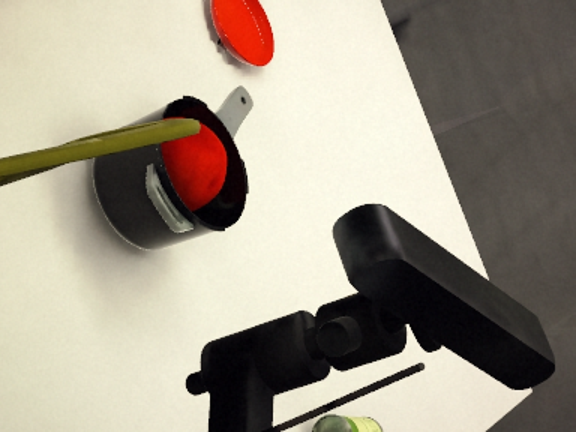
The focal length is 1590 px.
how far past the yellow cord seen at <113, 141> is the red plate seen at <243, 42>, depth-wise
Roughly 1.09 meters.
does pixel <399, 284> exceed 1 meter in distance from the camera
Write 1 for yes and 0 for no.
0
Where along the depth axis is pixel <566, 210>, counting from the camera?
Roughly 2.40 meters.
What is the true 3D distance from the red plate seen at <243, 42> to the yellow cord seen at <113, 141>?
Roughly 1.10 meters.
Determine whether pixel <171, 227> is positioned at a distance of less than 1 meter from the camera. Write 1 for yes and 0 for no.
0
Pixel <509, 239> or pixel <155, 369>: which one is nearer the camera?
Pixel <155, 369>.
